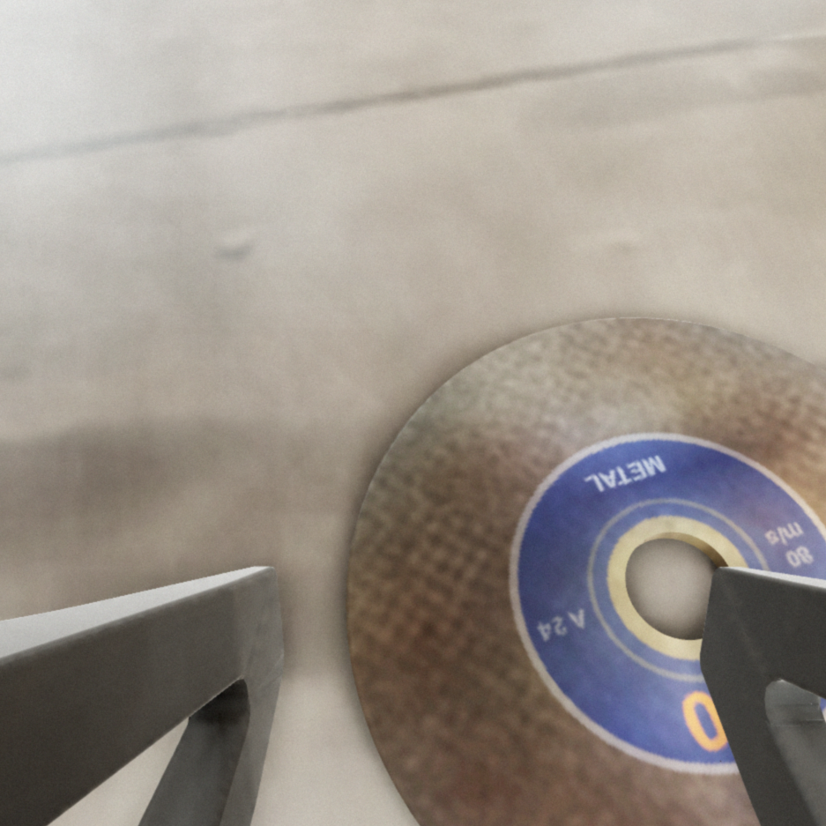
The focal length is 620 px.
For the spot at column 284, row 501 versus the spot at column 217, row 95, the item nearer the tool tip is the spot at column 284, row 501.
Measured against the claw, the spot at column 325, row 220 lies left.
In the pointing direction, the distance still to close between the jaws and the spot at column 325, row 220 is 70 mm.
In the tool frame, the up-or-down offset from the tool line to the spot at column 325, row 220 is 50 mm up.
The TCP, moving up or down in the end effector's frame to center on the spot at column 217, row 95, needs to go 79 mm up.
